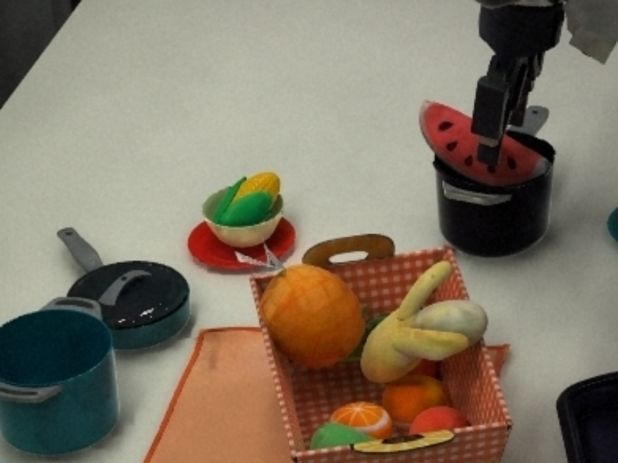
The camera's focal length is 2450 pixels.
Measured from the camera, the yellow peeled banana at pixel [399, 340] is 6.7 feet away.
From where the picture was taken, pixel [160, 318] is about 7.5 feet away.
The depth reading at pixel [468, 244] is 7.6 feet.
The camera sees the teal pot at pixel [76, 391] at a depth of 6.8 feet.
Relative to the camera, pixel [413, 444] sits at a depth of 6.3 feet.
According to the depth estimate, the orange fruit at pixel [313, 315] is 6.8 feet from the camera.
